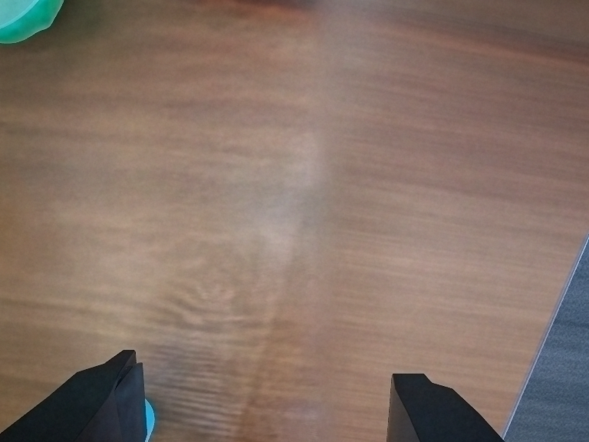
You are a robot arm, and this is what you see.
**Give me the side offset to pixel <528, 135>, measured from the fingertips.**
9.6 cm to the right

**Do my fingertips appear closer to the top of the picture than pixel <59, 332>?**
no

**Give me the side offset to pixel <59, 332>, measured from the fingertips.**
9.8 cm to the left

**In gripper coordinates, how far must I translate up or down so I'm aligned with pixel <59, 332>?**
3.2 cm down

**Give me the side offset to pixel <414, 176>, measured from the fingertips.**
5.4 cm to the right

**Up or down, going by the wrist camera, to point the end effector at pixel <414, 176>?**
up

